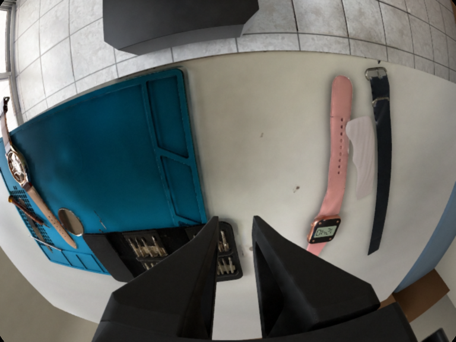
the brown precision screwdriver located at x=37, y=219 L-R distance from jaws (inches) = left 11.7
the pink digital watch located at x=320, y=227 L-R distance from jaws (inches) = right 3.8
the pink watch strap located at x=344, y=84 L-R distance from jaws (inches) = right 3.6
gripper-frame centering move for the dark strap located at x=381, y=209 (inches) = right 7.6 and down 2.0
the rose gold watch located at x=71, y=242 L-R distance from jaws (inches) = left 9.3
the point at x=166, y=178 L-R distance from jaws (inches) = left 2.3
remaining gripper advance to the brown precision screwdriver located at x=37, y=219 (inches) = 2.1
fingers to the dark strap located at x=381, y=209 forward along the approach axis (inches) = 2.7
